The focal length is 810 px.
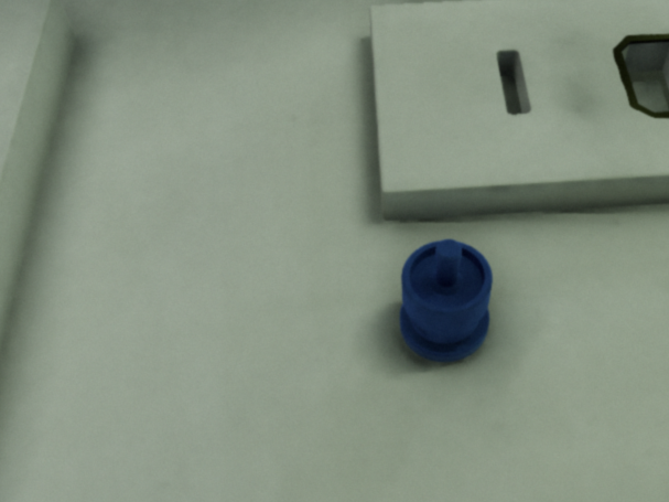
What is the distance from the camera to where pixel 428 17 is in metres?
0.165

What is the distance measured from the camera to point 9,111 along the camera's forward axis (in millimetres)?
152

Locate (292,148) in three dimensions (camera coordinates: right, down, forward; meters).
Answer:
(-0.008, -0.020, 0.160)

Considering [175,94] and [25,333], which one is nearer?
[25,333]

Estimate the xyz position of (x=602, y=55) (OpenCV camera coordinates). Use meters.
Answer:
(0.053, -0.038, 0.156)

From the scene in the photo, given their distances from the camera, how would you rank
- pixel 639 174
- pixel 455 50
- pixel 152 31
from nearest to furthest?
pixel 639 174, pixel 455 50, pixel 152 31

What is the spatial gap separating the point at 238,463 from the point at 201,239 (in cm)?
4.3

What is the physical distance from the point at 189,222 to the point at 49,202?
28 millimetres

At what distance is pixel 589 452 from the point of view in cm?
12.1

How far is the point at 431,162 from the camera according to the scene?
14.4cm

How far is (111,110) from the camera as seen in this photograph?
0.554 feet

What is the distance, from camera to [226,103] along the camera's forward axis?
0.168 metres

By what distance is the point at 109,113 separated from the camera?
16.9 centimetres

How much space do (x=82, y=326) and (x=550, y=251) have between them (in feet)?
0.268

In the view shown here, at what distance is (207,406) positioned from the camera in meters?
0.131

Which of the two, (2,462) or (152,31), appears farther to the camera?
(152,31)

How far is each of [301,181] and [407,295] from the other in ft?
0.138

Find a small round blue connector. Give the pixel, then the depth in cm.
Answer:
(440, 333), 12.6 cm
